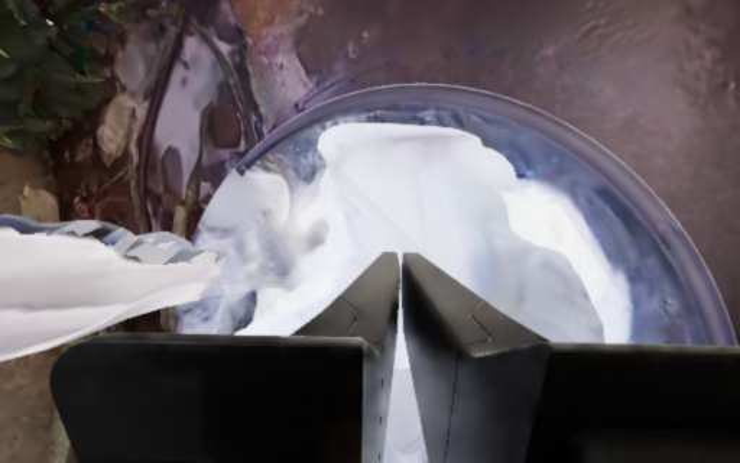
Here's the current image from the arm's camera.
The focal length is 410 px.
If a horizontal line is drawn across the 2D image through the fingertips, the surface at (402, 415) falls below it.
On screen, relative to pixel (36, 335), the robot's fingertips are higher.
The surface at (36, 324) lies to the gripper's left.
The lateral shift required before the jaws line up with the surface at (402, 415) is 1.8 cm right.
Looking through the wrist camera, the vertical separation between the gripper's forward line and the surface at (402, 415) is 22.5 cm down.
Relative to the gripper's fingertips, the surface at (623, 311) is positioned 17.5 cm right, 11.8 cm down and 15.4 cm forward.
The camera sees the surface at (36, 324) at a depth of 21.3 cm.
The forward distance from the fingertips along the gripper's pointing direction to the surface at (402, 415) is 15.5 cm.
